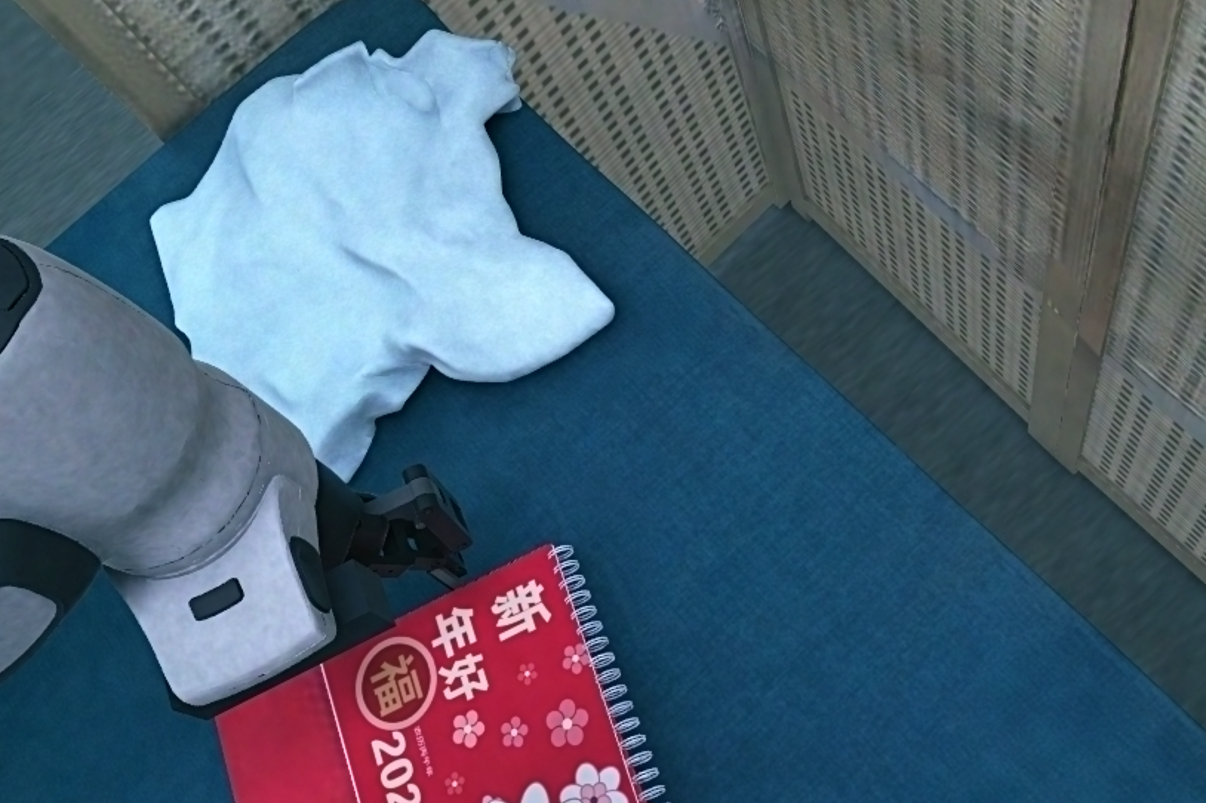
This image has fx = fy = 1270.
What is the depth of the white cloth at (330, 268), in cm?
83.0
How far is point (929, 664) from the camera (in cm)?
70.0
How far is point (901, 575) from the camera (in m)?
0.72
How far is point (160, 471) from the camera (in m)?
0.45
